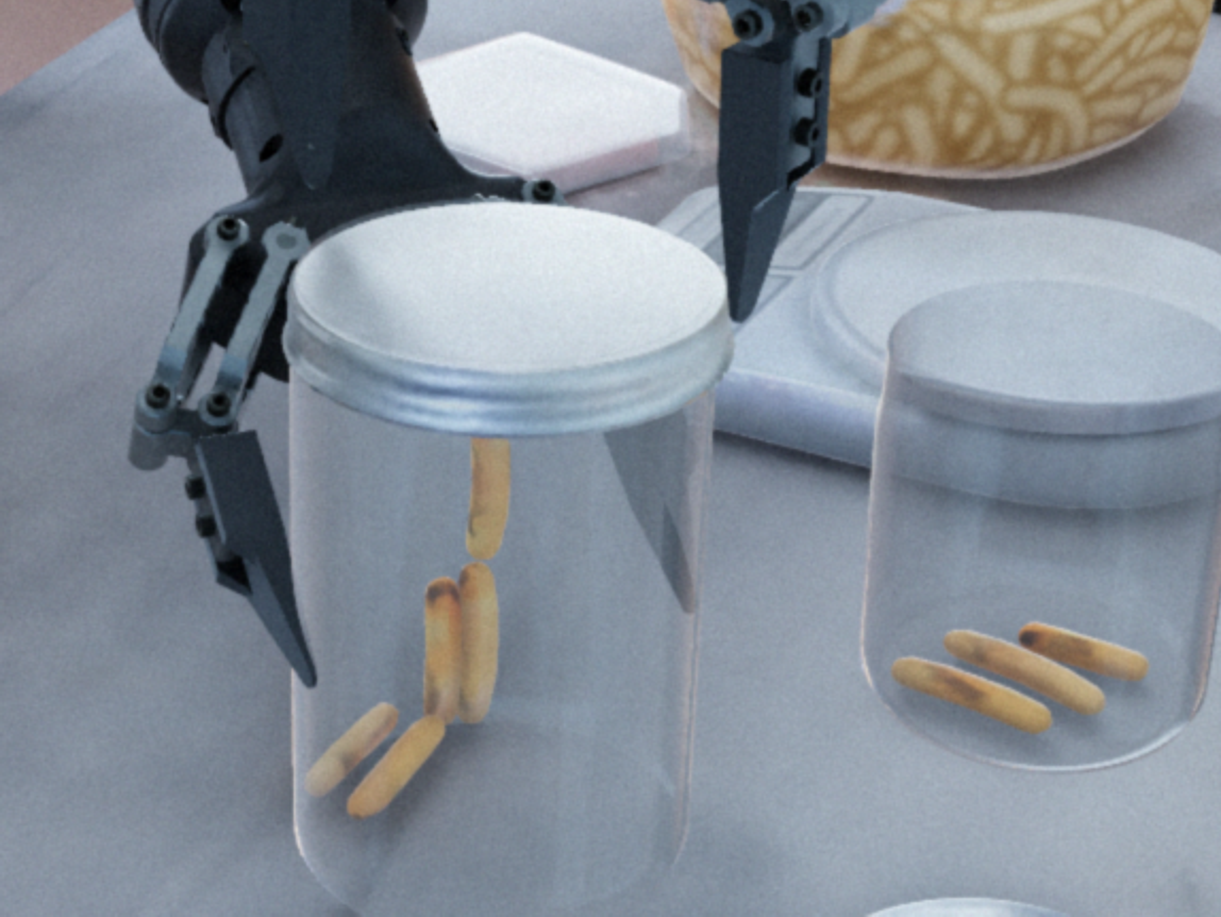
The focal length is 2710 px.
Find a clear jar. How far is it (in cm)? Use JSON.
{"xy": [1024, 515], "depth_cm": 62.1}
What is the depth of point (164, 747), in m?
0.644
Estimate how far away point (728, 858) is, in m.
0.622
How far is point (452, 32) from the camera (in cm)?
109.7
